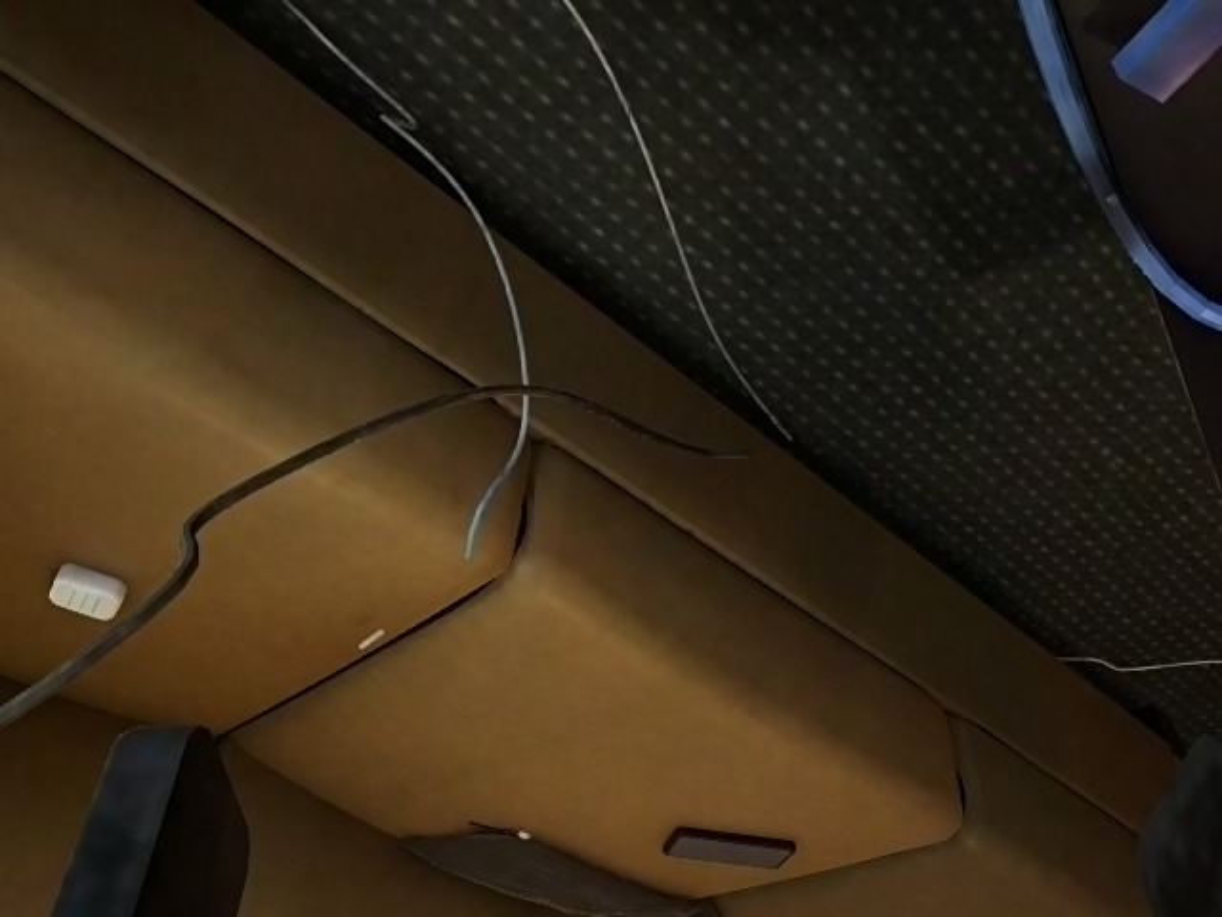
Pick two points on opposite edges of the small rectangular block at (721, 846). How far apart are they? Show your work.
Physical span ≈ 12.5 cm
Edge pixels: (666, 839), (790, 856)
Span in the image = √((790 - 666)² + (856 - 839)²) = 125 px
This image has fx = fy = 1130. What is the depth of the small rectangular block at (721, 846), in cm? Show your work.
Depth = focal length · physical span / span in the image = 1130 · 12.5 / 125 = 113.0 cm
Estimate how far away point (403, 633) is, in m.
0.95
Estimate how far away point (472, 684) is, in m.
0.96
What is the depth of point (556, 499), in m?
0.92
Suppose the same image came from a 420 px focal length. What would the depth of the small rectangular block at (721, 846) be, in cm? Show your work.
Depth = focal length · physical span / span in the image = 420 · 12.5 / 125 = 42.0 cm
